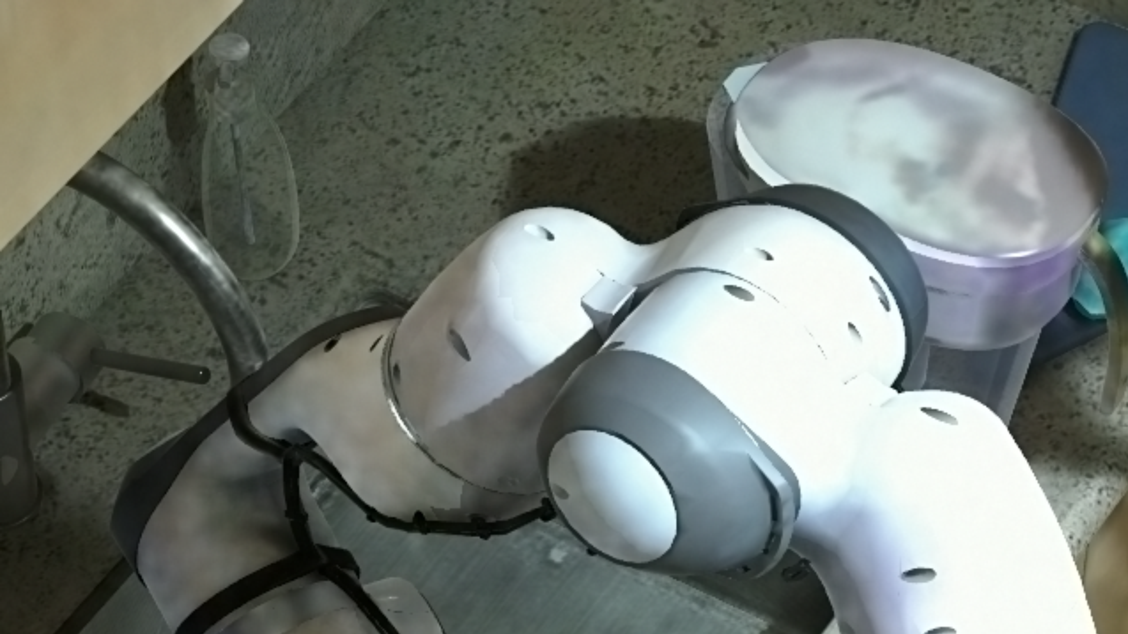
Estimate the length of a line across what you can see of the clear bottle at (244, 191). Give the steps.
Actual size: about 5.8 cm
Edge pixels: (202, 198), (295, 184)
Size in pixels = sqrt((295 - 202)^2 + (198 - 184)^2) = 94 px
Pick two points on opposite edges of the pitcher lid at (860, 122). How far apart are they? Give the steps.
Actual size: about 23.3 cm
Edge pixels: (729, 74), (1101, 211)
Size in pixels = sqrt((1101 - 729)^2 + (211 - 74)^2) = 396 px
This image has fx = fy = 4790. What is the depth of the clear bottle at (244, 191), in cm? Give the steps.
Depth = focal length * actual size / size in pixels = 4790 * 5.8 / 94 = 295.6 cm
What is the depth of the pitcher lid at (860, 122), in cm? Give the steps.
Depth = focal length * actual size / size in pixels = 4790 * 23.3 / 396 = 281.8 cm
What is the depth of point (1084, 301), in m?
2.953
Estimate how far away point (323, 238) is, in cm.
300.9
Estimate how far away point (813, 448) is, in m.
2.089
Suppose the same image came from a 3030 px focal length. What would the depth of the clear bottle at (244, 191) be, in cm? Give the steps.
Depth = focal length * actual size / size in pixels = 3030 * 5.8 / 94 = 187.0 cm
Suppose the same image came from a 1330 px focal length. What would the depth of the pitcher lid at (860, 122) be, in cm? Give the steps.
Depth = focal length * actual size / size in pixels = 1330 * 23.3 / 396 = 78.3 cm
